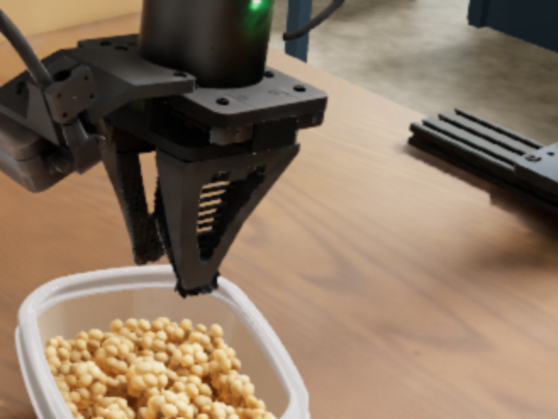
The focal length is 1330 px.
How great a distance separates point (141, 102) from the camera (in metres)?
0.564

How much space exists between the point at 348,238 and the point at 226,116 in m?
0.387

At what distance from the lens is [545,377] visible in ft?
2.543

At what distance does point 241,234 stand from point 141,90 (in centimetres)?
37.7

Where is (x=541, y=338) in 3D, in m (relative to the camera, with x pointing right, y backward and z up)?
(0.158, -0.813, -0.078)

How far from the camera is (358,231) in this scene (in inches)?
36.19

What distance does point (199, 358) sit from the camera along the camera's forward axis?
671mm

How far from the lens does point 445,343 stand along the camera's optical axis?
799 millimetres

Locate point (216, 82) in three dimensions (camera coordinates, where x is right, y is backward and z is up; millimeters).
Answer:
(-26, -558, 54)

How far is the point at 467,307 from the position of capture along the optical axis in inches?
33.01

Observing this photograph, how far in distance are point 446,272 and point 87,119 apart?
1.336ft

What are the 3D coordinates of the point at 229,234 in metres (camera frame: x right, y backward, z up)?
(-0.022, -0.607, -0.012)

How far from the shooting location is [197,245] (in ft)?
1.951

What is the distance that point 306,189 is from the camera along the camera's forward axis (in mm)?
973

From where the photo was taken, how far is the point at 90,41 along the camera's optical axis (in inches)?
23.46
